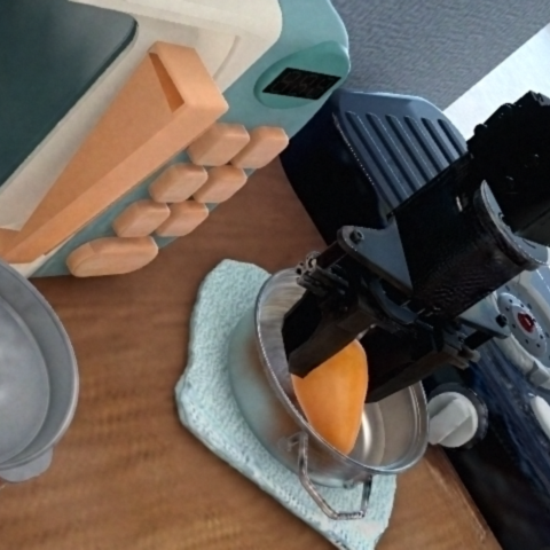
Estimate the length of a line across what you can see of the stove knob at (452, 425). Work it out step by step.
Physical size ≈ 2.8 cm
Opposite edges: (452, 391), (453, 446)
Size in pixels = √((453 - 452)² + (446 - 391)²) = 55 px
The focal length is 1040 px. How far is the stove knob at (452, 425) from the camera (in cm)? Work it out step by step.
Distance = focal length × physical size / size in pixels = 1040 × 2.8 / 55 = 52.9 cm
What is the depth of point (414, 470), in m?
0.512
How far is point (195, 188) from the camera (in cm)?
37.4
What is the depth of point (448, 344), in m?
0.437
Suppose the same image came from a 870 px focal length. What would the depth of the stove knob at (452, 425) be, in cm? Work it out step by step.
Distance = focal length × physical size / size in pixels = 870 × 2.8 / 55 = 44.3 cm
